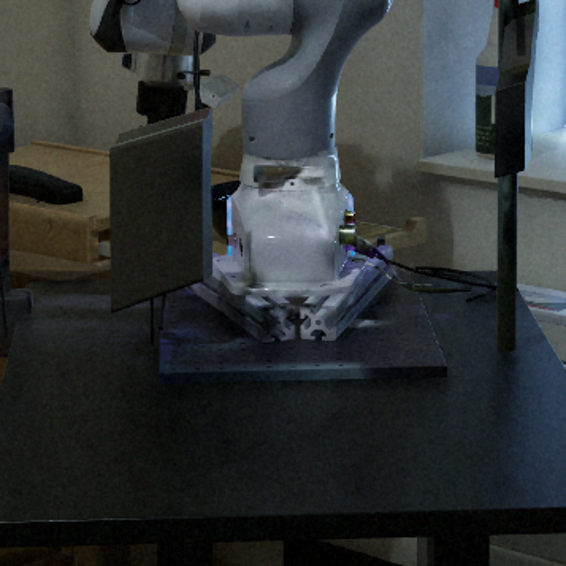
For this image, determine the depth of the black elongated case at pixel (x=53, y=191).
A. 12 ft
B. 21 ft
C. 3 ft
D. 6 ft
A.
Where along the depth axis is the point at (x=72, y=433), counting from the camera?
A. 8 ft
B. 12 ft
C. 5 ft
A.
Distance of the point at (x=216, y=558) from the lens?
A. 12 ft
B. 7 ft
A.
Give me the depth of the point at (x=219, y=287).
A. 1 ft
B. 4 ft
C. 2 ft
D. 9 ft
D.
